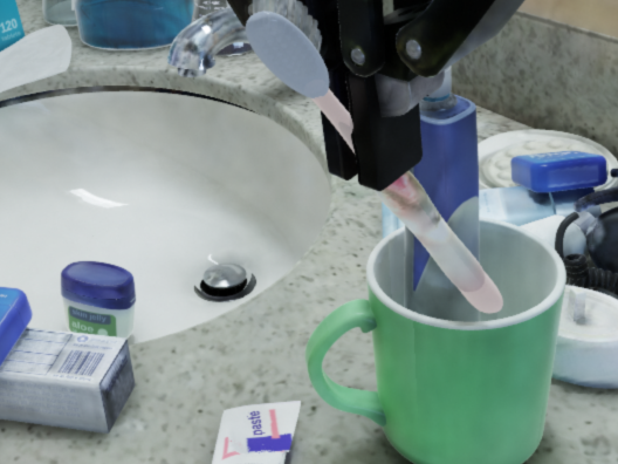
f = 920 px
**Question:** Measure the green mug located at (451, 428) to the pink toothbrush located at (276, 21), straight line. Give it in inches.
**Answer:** ~8.2 in

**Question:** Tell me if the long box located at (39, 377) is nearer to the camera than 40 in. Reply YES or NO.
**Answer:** YES

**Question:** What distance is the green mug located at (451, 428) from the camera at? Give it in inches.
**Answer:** 14.6 in.

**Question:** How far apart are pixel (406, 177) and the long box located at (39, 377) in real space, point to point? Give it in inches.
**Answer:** It comes to 8.7 in.

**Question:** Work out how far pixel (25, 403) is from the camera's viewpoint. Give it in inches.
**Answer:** Its depth is about 16.8 in.

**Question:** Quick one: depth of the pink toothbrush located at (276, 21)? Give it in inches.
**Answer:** That's 8.6 in.

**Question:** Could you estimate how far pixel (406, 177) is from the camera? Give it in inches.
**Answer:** Close to 11.0 in.

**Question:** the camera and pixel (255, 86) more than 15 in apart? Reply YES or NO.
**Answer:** YES

